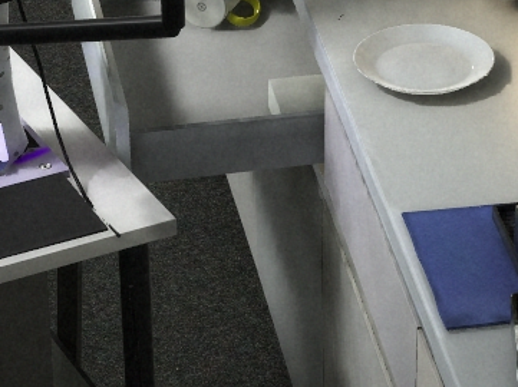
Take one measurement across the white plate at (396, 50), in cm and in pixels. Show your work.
Actual size ≈ 18.9 cm
Edge pixels: (352, 59), (495, 59)
Size in the image = 495 - 352 = 143 px
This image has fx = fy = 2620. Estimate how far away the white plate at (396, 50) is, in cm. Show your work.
Distance = focal length · actual size / size in the image = 2620 · 18.9 / 143 = 346.3 cm
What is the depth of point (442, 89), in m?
3.43
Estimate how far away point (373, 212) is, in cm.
330.0
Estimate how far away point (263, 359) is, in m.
4.45
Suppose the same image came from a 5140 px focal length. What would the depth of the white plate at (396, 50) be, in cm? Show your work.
Distance = focal length · actual size / size in the image = 5140 · 18.9 / 143 = 679.3 cm
